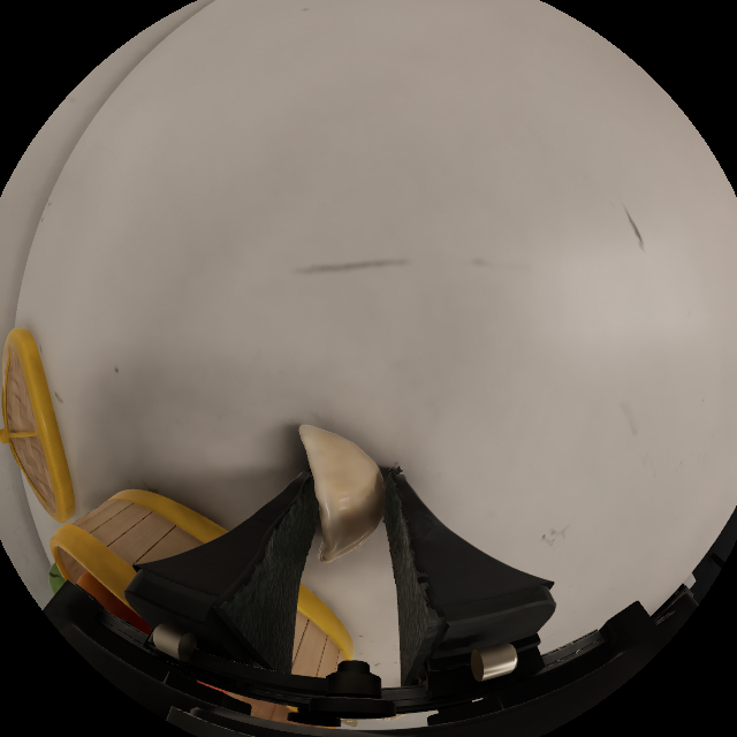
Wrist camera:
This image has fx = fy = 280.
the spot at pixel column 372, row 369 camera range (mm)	97
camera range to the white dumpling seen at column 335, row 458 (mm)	84
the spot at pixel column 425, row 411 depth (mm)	97
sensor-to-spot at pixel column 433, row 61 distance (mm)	75
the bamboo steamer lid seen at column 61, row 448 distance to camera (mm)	129
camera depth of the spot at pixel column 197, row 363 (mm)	104
